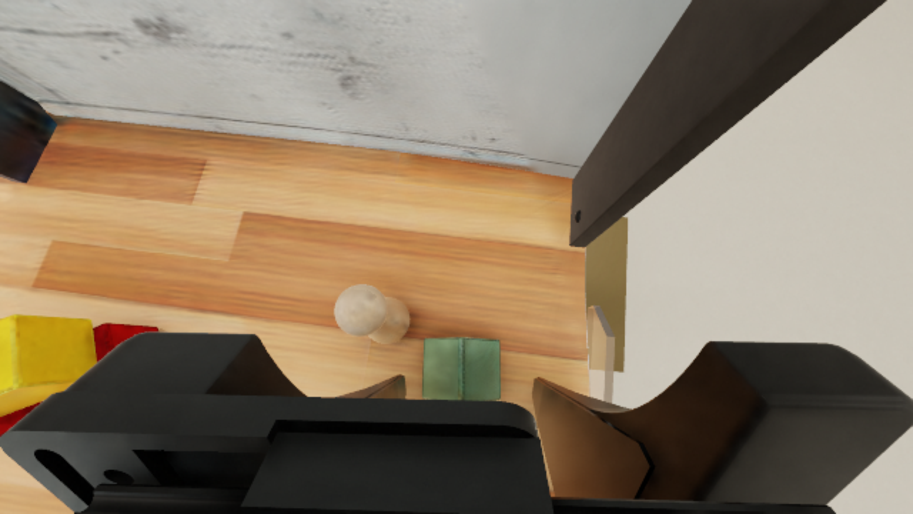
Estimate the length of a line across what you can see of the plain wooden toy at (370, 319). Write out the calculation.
Real span ≈ 1.8 cm
Edge pixels: (366, 335), (379, 290)
Span in the image = √((379 − 366)² + (335 − 290)²) = 47 px
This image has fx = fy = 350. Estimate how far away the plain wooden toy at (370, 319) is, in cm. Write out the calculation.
Distance = focal length × real span / span in the image = 350 × 1.8 / 47 = 13.4 cm
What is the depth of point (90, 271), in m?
0.196
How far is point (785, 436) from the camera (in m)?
0.045
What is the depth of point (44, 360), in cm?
13.5
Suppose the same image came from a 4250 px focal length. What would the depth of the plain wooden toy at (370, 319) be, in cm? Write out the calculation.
Distance = focal length × real span / span in the image = 4250 × 1.8 / 47 = 162.8 cm
